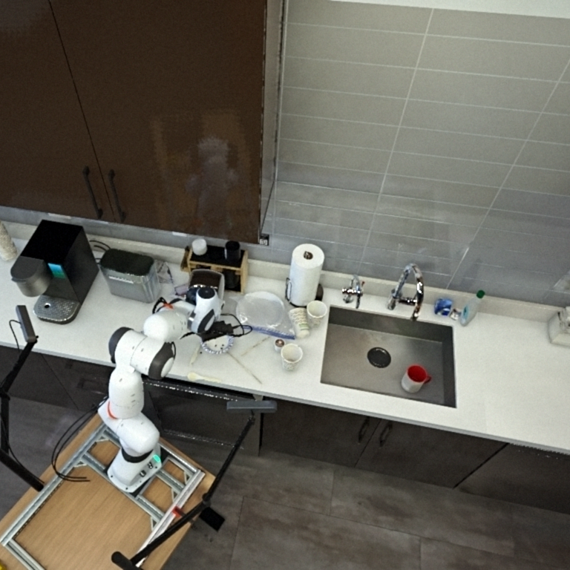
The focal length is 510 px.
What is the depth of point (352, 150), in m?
1.817
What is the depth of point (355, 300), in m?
2.408
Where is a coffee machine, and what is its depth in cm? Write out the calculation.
Position in the image: (53, 274)
Endpoints: (50, 296), (62, 222)
Size in the image = √((62 - 50)² + (296 - 222)²) = 75 px
Actual size ≈ 36.0 cm
Distance from the camera = focal length · actual size / size in the image = 510 · 36.0 / 75 = 244.8 cm
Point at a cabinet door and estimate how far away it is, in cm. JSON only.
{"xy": [443, 457], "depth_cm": 230.7}
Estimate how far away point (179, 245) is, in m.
2.471
